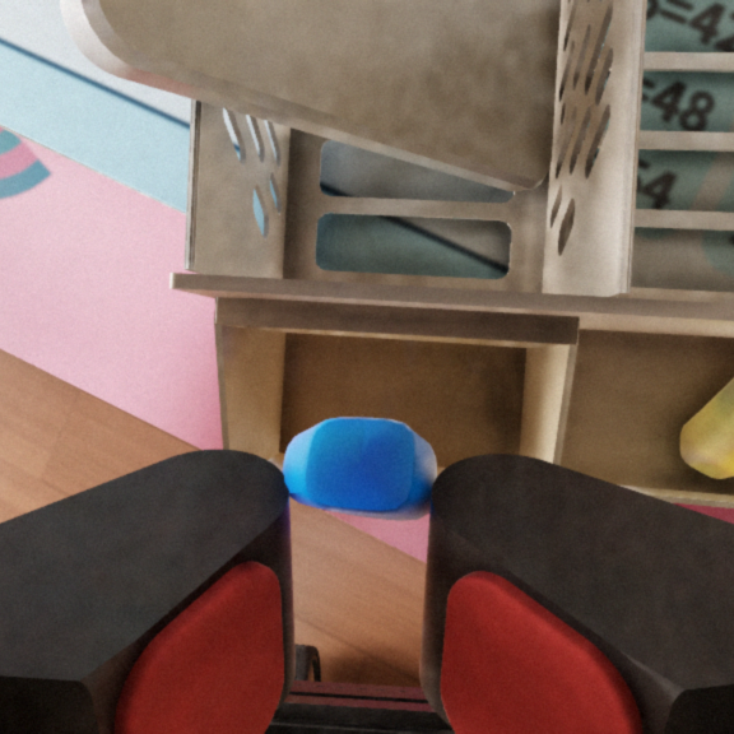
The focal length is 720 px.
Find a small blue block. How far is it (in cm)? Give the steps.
Position in the image: (324, 465)
Edges: (353, 514), (367, 418)
Size in the image = √((367 − 353)² + (514 − 418)²) = 97 px
True size ≈ 1.4 cm
Depth = focal length × true size ÷ size in the image = 720 × 1.4 ÷ 97 = 10.4 cm
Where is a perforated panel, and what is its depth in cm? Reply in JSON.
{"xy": [223, 200], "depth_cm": 16.4}
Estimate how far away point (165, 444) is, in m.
1.045
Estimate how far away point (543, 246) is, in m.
0.223
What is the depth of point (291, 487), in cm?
10.9
